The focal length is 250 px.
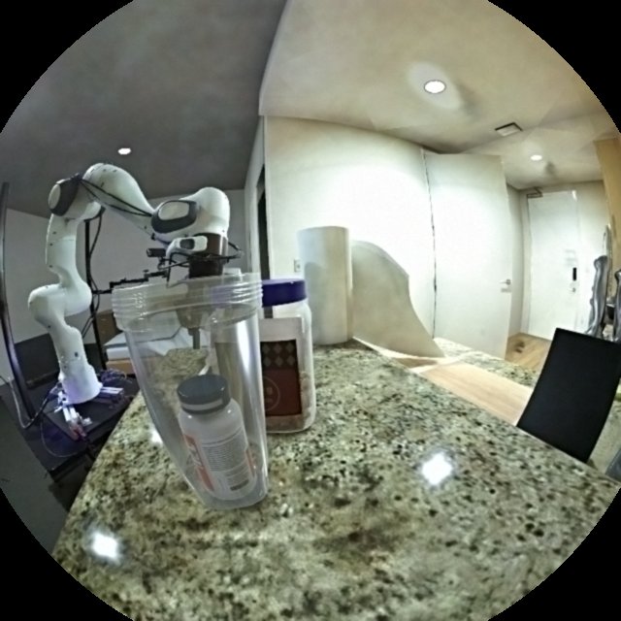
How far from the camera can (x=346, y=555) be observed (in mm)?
109

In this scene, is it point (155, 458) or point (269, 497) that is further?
point (155, 458)

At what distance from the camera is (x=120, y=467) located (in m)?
0.174

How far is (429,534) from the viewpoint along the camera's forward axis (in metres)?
0.113

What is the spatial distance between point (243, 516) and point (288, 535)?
0.042 meters

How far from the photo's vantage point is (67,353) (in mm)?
497

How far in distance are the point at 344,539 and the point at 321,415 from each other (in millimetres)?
178

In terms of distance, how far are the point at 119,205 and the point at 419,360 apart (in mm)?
908

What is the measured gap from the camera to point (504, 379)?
45.4cm

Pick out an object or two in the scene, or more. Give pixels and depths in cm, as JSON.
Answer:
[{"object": "clear plastic container", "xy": [206, 327], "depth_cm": 11.5}, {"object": "white paper towel roll", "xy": [342, 295], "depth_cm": 57.6}]

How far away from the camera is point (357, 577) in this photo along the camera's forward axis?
0.089 m

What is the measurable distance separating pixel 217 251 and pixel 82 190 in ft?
1.544

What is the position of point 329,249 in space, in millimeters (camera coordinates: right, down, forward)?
(43, -138, 550)

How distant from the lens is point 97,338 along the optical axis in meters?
0.904

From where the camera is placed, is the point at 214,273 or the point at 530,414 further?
the point at 214,273

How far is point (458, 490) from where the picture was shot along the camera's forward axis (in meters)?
0.147

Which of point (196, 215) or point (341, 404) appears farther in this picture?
point (196, 215)

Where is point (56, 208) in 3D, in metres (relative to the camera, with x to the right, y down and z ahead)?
(-0.664, -0.268, 0.355)
